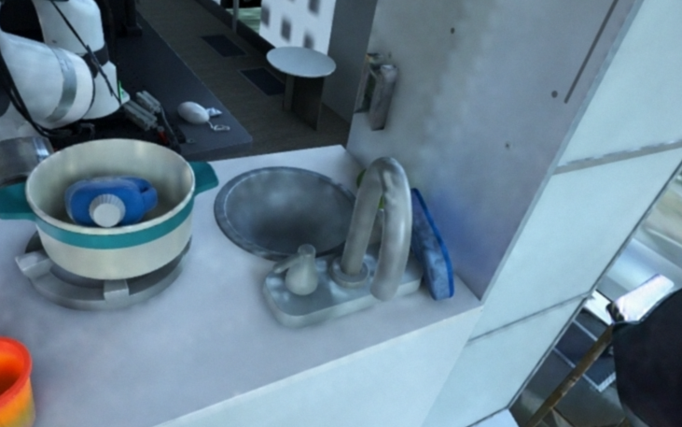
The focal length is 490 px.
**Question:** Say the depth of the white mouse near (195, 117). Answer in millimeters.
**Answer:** ~1199 mm.

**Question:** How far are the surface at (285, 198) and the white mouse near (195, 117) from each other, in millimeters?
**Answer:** ~684 mm.

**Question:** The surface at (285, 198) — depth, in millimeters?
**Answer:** ~614 mm.

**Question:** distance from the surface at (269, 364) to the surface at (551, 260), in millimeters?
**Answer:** ~324 mm.

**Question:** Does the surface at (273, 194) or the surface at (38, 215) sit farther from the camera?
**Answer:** The surface at (273, 194).

